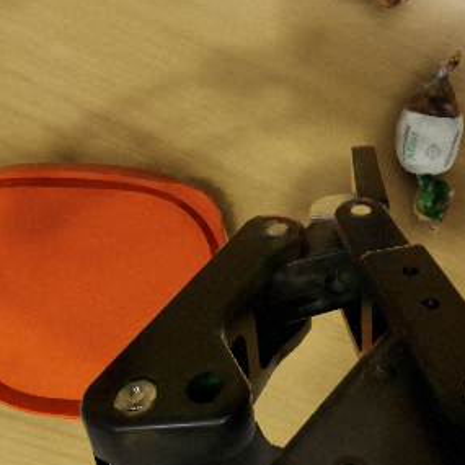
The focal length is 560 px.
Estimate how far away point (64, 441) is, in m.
0.260
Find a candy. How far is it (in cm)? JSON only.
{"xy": [425, 118], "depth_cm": 18.2}
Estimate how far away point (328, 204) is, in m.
0.138
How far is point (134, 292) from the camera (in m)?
0.217
